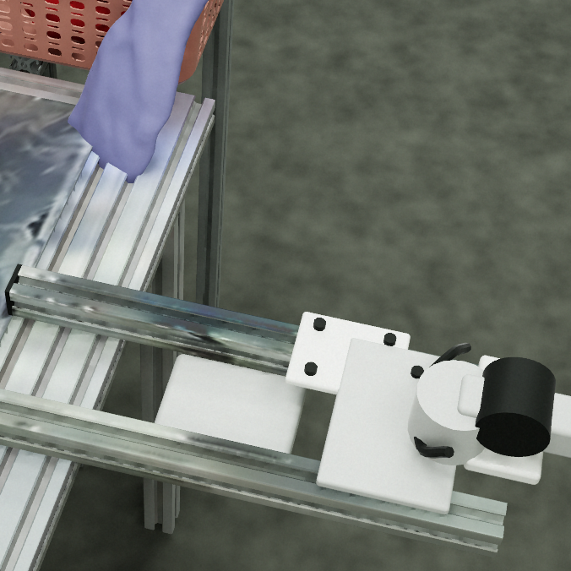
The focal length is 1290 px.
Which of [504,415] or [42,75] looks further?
[42,75]

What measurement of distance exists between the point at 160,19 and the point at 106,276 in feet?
0.722

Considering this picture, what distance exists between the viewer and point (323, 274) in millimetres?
2075

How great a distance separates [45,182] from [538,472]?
1.611 feet

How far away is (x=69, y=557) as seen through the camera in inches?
67.97

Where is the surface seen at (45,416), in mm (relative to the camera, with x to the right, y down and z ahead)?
(-175, 95, 940)

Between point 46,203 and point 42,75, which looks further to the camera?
point 42,75

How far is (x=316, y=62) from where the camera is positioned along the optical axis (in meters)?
2.403

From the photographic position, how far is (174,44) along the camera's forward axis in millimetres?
1081

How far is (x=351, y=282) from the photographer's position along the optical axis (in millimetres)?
2068

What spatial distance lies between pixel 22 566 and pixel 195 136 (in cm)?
44.5

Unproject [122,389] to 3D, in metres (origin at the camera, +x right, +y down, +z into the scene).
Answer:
(-0.240, 0.154, 1.905)

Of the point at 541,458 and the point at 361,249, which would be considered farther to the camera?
the point at 361,249

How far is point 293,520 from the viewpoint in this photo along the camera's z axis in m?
1.786

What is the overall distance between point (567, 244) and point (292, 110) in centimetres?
54.5

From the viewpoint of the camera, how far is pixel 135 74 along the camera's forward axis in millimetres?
1097

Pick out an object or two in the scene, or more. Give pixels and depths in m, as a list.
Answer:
- lilac shirt (114, 109): 1.120 m

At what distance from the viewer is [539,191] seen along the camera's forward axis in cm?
223.0
